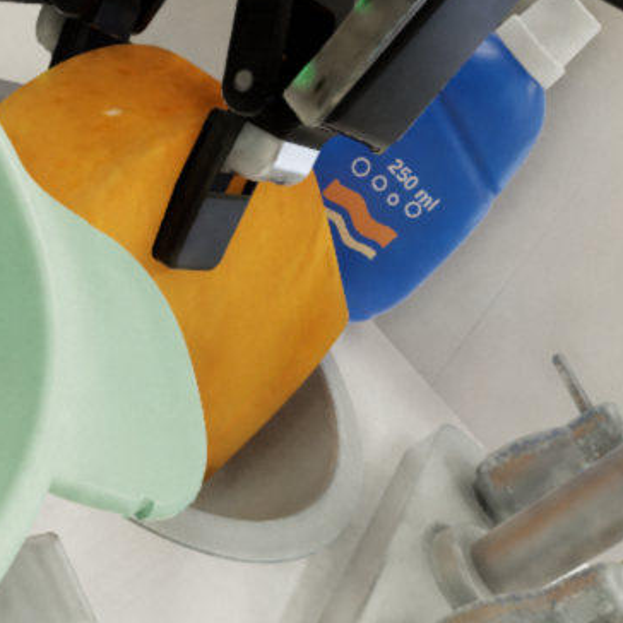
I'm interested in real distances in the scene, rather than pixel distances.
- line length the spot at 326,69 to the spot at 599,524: 5.0 inches
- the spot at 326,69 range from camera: 7.4 inches
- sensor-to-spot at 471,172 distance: 12.4 inches
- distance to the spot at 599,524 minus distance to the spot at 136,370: 5.5 inches
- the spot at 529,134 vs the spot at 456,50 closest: the spot at 456,50
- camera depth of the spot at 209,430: 10.8 inches
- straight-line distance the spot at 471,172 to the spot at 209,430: 4.7 inches
